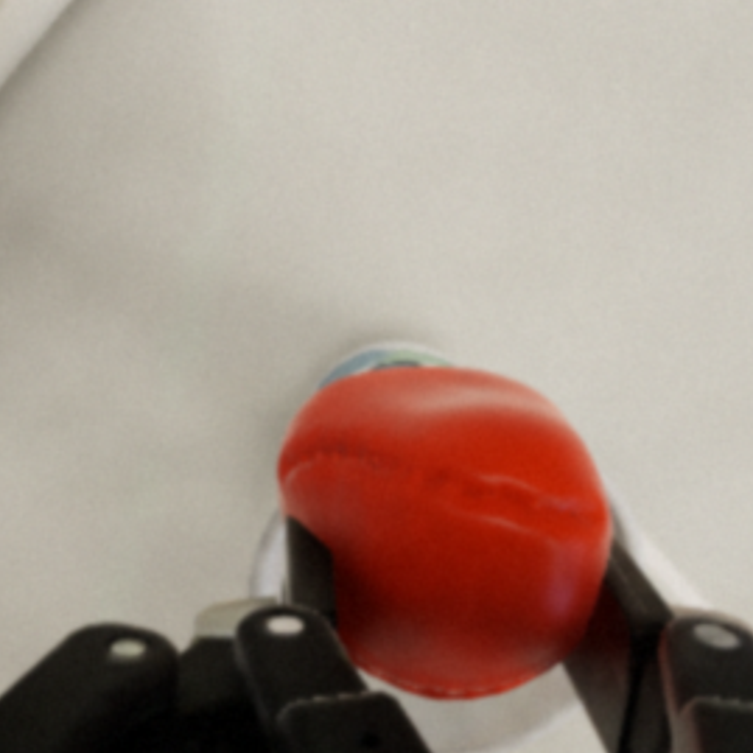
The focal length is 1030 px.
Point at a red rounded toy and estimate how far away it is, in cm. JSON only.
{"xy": [499, 572], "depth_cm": 13.2}
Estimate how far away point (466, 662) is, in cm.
14.5
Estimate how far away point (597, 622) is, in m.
0.151
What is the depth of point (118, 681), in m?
0.110
